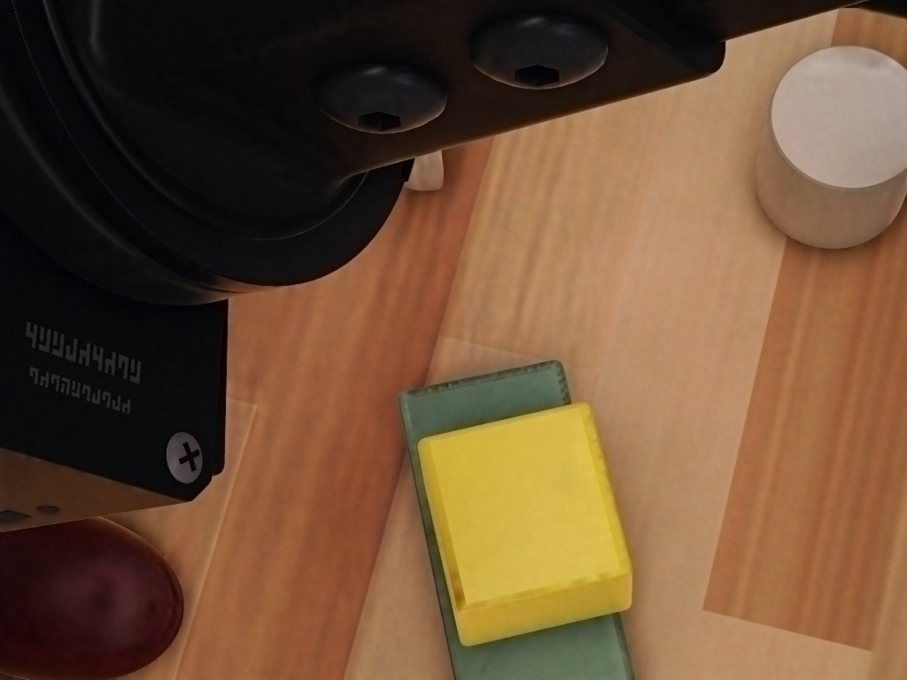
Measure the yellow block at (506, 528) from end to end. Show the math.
True size ≈ 2.9 cm
Endpoints: (437, 544), (615, 503)
Size in the image = √((615 - 437)² + (544 - 503)²) = 183 px
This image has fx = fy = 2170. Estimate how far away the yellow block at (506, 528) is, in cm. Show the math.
Distance = focal length · true size / size in the image = 2170 · 2.9 / 183 = 34.4 cm
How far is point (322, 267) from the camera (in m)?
0.16
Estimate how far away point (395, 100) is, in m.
0.14
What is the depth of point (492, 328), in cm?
41.3
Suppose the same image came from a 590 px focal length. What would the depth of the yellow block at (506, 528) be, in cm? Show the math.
Distance = focal length · true size / size in the image = 590 · 2.9 / 183 = 9.3 cm
